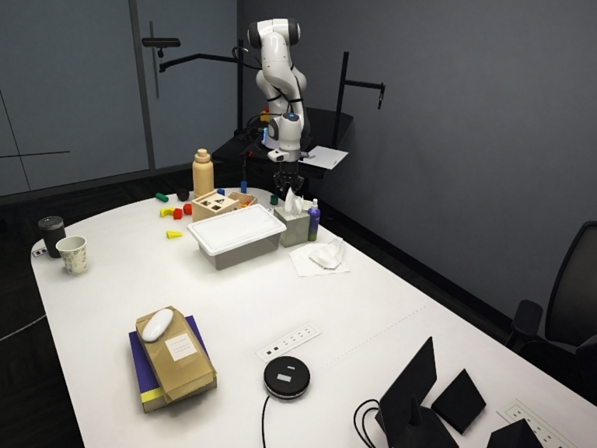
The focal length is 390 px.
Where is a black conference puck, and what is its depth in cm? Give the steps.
Location: (282, 379)
Opposite edges: (263, 378), (310, 378)
Span in the image = 310 - 263 = 47 px
Actual span ≈ 12.4 cm
Depth = focal length × actual span / span in the image = 390 × 12.4 / 47 = 102.9 cm
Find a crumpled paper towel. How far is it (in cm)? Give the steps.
Location: (329, 259)
Opposite edges: (293, 264), (342, 254)
Span in the image = √((342 - 293)² + (264 - 254)²) = 50 px
Actual span ≈ 20.7 cm
Depth = focal length × actual span / span in the image = 390 × 20.7 / 50 = 161.5 cm
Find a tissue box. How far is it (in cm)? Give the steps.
Location: (298, 236)
Opposite edges: (286, 192), (298, 244)
Span in the image = √((298 - 286)² + (244 - 192)²) = 53 px
Actual span ≈ 22.2 cm
Depth = focal length × actual span / span in the image = 390 × 22.2 / 53 = 163.4 cm
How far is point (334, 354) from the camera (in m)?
1.153
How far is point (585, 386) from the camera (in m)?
1.445
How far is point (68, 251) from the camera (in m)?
1.287
